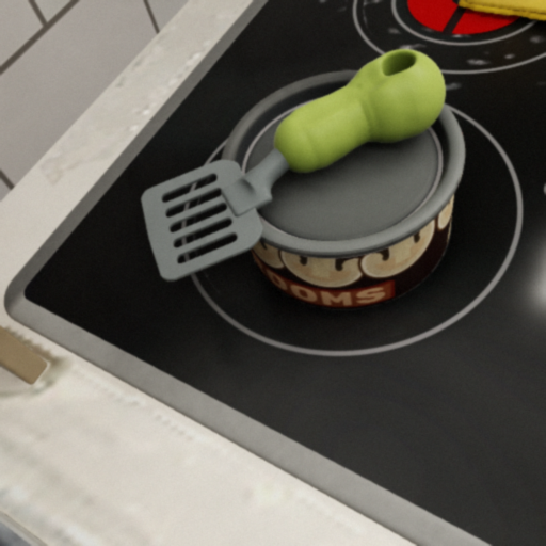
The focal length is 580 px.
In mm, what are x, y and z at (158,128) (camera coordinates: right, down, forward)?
(-46, -58, 231)

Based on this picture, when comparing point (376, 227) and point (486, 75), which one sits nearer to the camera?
point (376, 227)

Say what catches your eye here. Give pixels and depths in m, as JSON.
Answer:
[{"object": "spatula", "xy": [375, 101], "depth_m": 0.146}]

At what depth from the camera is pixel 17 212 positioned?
0.222 m

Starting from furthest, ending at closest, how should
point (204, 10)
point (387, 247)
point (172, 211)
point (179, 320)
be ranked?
point (204, 10) → point (172, 211) → point (179, 320) → point (387, 247)

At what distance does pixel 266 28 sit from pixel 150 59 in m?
0.053

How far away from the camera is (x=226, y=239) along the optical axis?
0.194 meters

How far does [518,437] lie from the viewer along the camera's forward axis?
0.143 meters

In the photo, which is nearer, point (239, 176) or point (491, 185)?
point (239, 176)

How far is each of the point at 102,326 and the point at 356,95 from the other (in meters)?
0.105

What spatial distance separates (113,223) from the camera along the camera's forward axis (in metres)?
0.208

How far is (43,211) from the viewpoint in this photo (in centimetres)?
22.0

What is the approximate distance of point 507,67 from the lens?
213mm

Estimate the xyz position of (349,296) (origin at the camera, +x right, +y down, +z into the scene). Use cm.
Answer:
(2.2, 0.7, 16.4)

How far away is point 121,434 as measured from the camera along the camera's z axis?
16.5cm

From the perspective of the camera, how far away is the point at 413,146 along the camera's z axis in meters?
0.161

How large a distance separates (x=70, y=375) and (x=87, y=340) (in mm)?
12

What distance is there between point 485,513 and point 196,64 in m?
0.204
